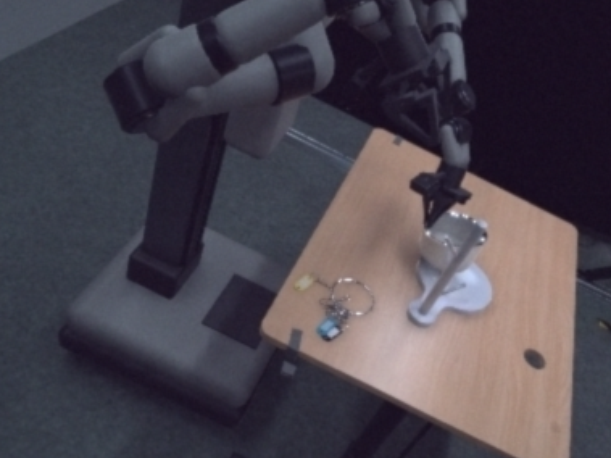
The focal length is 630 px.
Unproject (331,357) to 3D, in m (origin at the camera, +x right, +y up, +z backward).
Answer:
(0.045, -0.223, -1.076)

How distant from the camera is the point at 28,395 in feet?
4.911

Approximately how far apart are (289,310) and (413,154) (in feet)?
2.268

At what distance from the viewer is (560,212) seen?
271.8cm

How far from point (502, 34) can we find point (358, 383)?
1855mm

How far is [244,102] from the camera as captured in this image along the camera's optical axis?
2.954 ft

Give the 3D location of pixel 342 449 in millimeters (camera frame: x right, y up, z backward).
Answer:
(99, -587, -1625)

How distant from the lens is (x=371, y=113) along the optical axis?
2861mm

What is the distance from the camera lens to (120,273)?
157.7 cm

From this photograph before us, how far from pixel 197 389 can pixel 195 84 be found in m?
0.895

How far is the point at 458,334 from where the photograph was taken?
1.211 meters

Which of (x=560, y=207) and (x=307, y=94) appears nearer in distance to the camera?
(x=307, y=94)

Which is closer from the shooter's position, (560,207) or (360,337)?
(360,337)

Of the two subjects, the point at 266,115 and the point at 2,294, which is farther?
the point at 2,294

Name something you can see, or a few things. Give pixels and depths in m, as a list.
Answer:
- white peg stand (471, 289): 1.296 m
- silver key ring (326, 326): 1.117 m

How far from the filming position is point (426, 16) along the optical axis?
135.1 centimetres

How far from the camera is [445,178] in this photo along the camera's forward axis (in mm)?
1245

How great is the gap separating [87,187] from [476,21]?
158.2 centimetres
